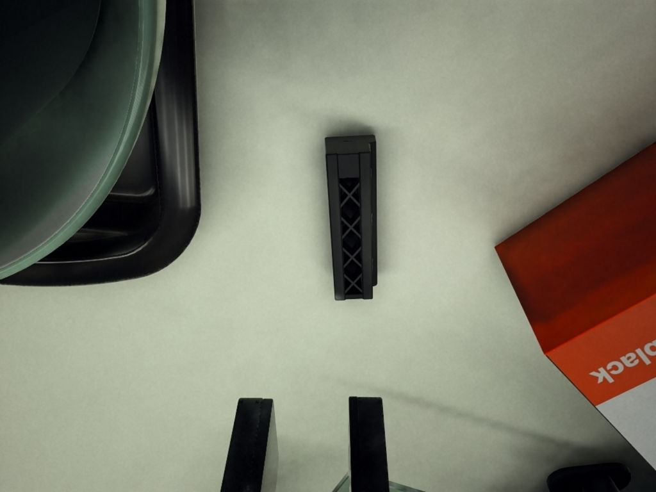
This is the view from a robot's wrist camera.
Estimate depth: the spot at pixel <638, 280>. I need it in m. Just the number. 0.165
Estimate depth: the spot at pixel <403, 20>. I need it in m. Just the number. 0.177
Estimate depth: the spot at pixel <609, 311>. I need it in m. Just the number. 0.165
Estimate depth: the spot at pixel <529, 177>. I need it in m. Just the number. 0.209
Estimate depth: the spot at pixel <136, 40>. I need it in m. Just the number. 0.138
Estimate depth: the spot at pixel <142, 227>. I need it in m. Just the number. 0.199
